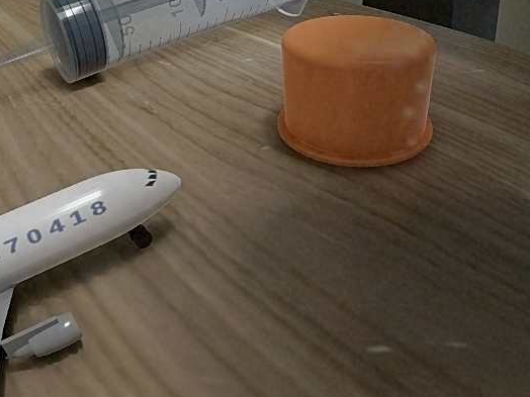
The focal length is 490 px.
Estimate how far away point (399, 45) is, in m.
0.161
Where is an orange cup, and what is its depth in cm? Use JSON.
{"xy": [369, 81], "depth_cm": 15.1}
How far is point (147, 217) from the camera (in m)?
0.125
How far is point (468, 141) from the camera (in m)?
0.178
